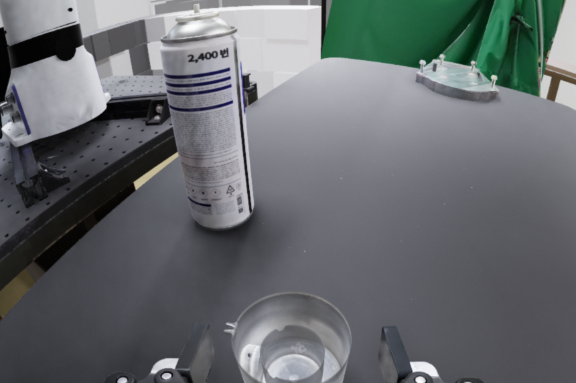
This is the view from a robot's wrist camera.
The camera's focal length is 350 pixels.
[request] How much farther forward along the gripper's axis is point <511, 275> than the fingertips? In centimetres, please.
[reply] 8.0
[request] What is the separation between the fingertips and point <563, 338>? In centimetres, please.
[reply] 20.8
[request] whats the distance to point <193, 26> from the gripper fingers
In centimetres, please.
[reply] 20.4
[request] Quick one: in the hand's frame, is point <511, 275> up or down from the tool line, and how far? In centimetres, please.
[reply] 1.5 down
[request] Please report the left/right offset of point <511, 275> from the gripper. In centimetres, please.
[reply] 18.2 to the right
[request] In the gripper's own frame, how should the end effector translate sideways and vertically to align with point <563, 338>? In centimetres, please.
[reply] 20.4 to the right; 4.0 down
